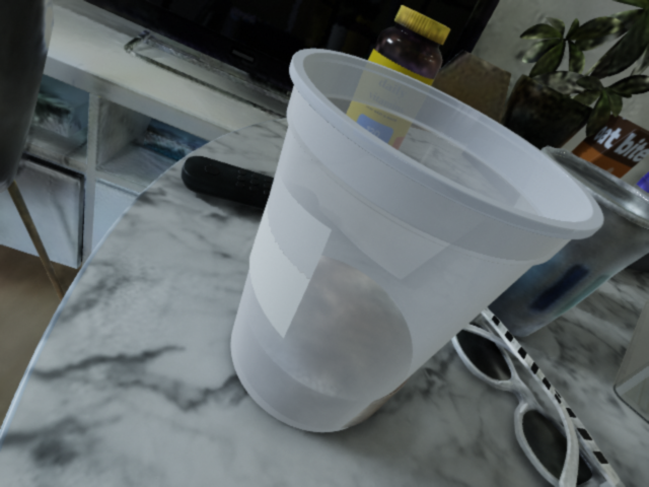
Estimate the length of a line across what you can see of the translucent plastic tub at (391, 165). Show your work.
True size ≈ 13.9 cm
Edges: (391, 396), (456, 99)
Apparent size = √((456 - 391)² + (396 - 99)²) = 304 px
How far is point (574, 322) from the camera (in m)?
0.354
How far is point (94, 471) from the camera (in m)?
0.135
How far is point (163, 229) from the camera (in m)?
0.241
